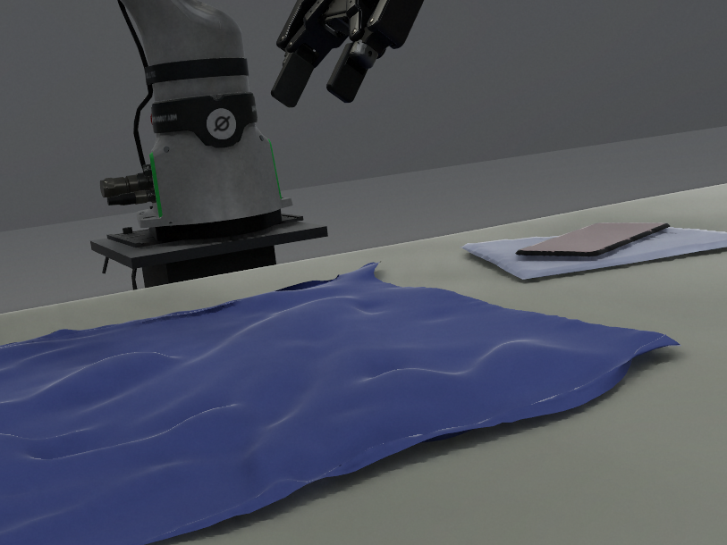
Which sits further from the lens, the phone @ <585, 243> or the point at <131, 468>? The phone @ <585, 243>.
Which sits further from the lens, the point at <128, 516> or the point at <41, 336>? The point at <41, 336>.
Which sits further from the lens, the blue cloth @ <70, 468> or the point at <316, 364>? The point at <316, 364>.
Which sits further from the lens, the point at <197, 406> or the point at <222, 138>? The point at <222, 138>.
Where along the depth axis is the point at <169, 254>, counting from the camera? Roughly 1.126 m.
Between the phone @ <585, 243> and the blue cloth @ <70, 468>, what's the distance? Roughly 0.543 m.
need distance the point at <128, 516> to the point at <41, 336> Roughly 0.408 m.
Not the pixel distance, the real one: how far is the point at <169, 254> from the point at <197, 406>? Roughly 0.594 m.
